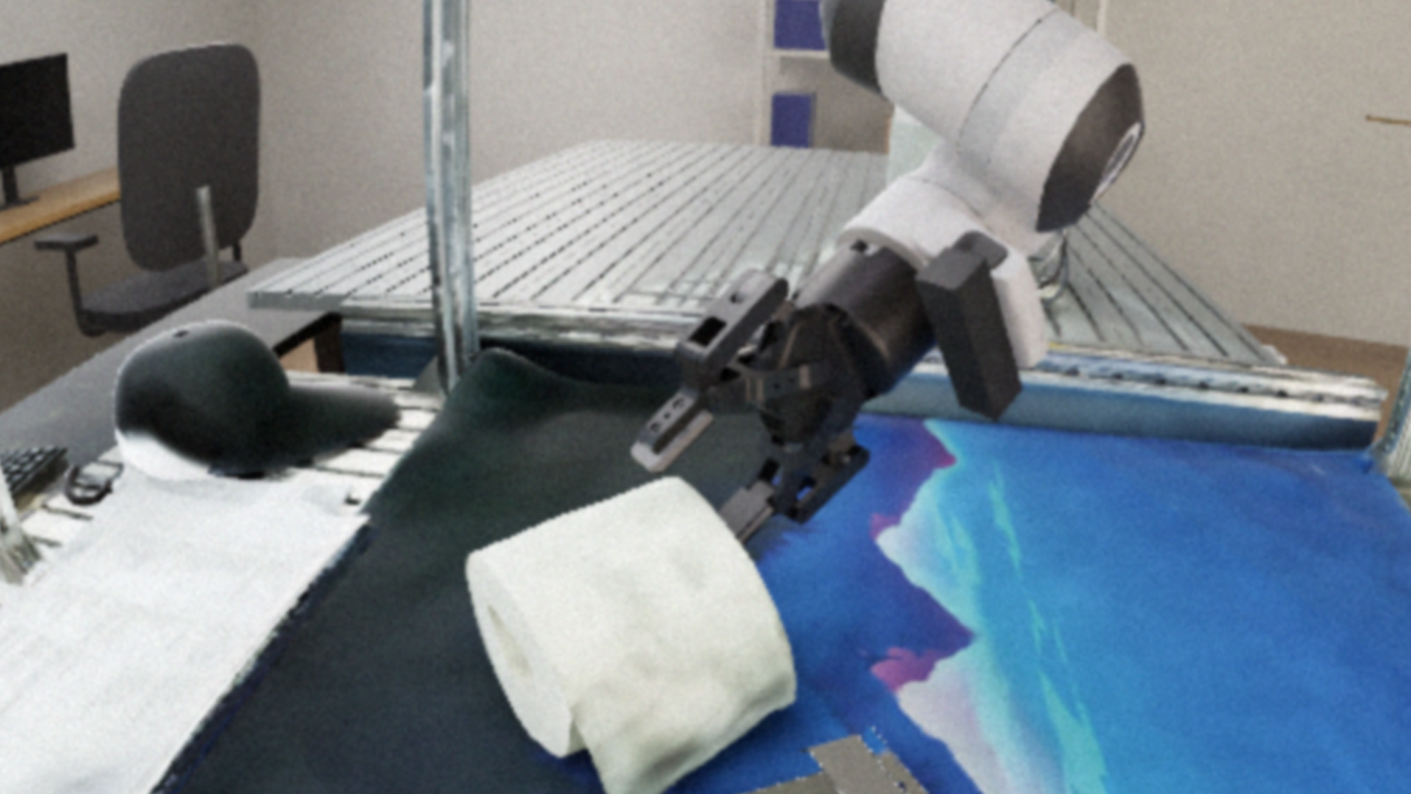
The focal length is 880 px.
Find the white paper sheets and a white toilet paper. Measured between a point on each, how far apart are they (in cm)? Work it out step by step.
White paper sheets: pixel (130, 674), depth ≈ 37.8 cm
White toilet paper: pixel (638, 613), depth ≈ 36.6 cm
Difference across the image ≈ 31.0 cm
Depth difference = 37.8 − 36.6 = 1.2 cm
Distance = √(difference across the image² + depth difference²) = √(31.0² + 1.2²) = 31.0 cm
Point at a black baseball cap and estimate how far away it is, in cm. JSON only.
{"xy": [245, 408], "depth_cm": 59.6}
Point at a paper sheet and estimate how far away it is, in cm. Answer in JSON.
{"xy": [321, 503], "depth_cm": 56.1}
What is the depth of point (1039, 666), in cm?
45.6
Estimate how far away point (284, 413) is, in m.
0.63
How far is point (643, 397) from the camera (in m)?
0.74
